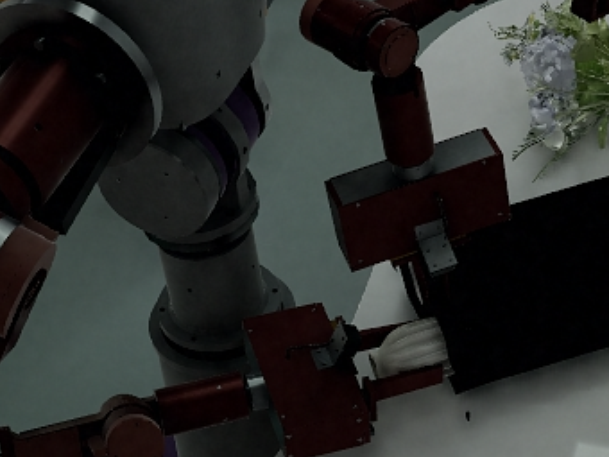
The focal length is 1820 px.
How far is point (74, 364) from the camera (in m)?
2.97
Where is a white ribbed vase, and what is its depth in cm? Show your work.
Position in the image: (391, 359)
Opposite edges: (371, 366), (445, 344)
Apparent span = sqrt((445 - 371)^2 + (366 - 344)^2) = 77 px
Real span ≈ 7.5 cm
Depth = focal length * real span / apparent span = 1820 * 7.5 / 77 = 177.3 cm
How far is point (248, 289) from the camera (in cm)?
189.0
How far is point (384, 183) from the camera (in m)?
1.67
